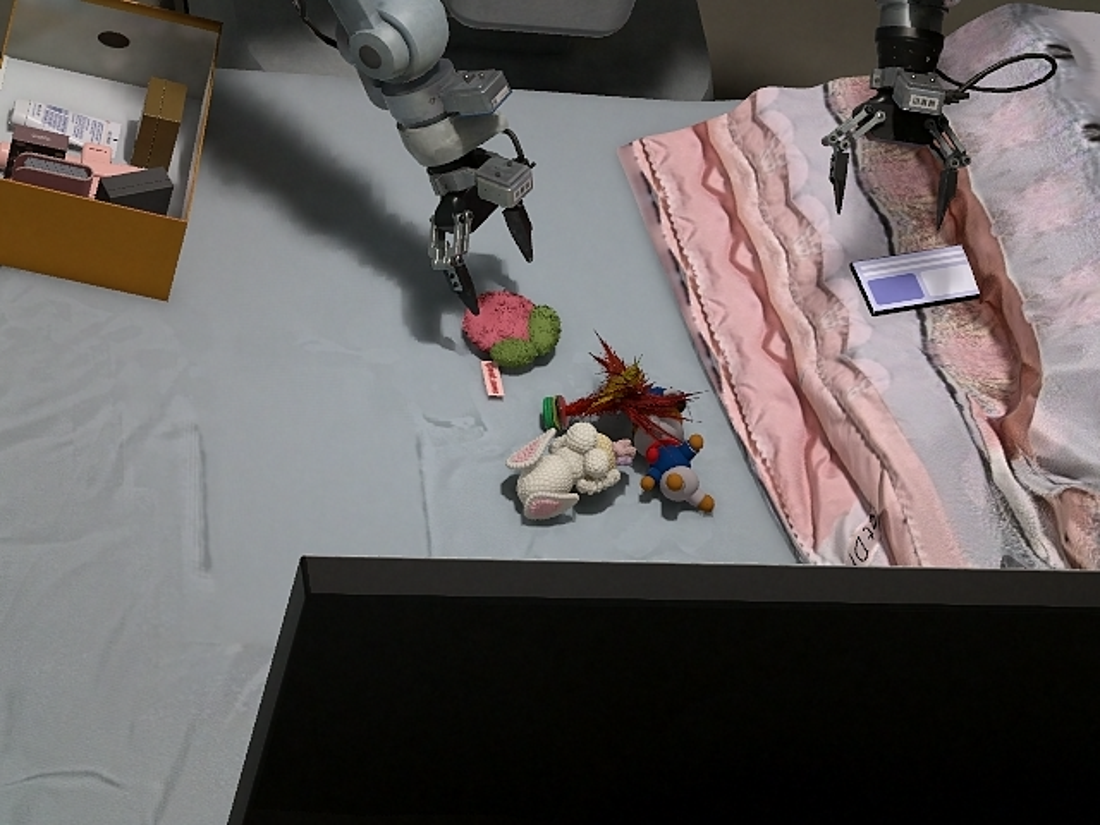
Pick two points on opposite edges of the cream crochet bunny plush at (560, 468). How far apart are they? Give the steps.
Physical size ≈ 10.9 cm
Opposite edges: (517, 492), (610, 441)
Size in the image = sqrt((610 - 517)^2 + (492 - 441)^2) = 106 px
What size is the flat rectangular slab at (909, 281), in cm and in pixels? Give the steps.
Physical size ≈ 12.1 cm
Opposite edges: (859, 290), (970, 271)
Size in the image = sqrt((970 - 859)^2 + (290 - 271)^2) = 113 px
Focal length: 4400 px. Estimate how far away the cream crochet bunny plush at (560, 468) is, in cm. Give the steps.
Depth = focal length * physical size / size in the image = 4400 * 10.9 / 106 = 452.5 cm
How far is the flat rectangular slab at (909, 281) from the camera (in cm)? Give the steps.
Depth = focal length * physical size / size in the image = 4400 * 12.1 / 113 = 471.2 cm
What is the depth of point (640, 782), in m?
2.460
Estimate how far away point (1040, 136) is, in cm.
448.6
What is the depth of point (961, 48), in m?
4.593
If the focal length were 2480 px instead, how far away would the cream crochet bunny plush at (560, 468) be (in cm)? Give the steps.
Depth = focal length * physical size / size in the image = 2480 * 10.9 / 106 = 255.0 cm
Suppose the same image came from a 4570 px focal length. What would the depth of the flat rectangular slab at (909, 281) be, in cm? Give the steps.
Depth = focal length * physical size / size in the image = 4570 * 12.1 / 113 = 489.4 cm
